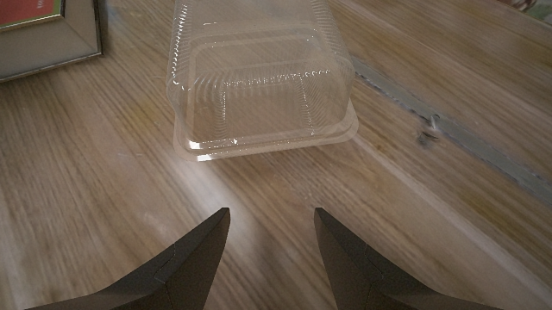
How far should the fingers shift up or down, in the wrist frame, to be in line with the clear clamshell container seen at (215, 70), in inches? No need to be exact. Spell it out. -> Up: three inches
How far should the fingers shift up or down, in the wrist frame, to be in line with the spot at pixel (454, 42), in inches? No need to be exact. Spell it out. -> Up: five inches
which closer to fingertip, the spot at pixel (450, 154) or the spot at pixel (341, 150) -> The spot at pixel (341, 150)
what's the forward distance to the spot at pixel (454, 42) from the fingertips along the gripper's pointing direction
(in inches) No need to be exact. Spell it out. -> Seven inches
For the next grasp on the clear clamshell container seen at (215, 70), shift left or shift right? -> Left
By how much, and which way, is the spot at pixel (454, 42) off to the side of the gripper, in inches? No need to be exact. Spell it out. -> Right: nine inches
